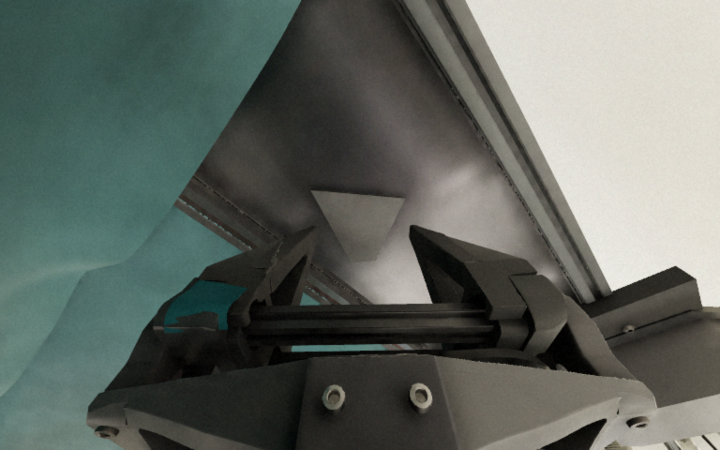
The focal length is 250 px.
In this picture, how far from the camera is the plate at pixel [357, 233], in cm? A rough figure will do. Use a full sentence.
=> From where the picture was taken, the plate at pixel [357, 233] is about 19 centimeters away.
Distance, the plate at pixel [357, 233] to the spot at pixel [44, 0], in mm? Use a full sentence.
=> The actual distance between the plate at pixel [357, 233] and the spot at pixel [44, 0] is close to 162 millimeters.
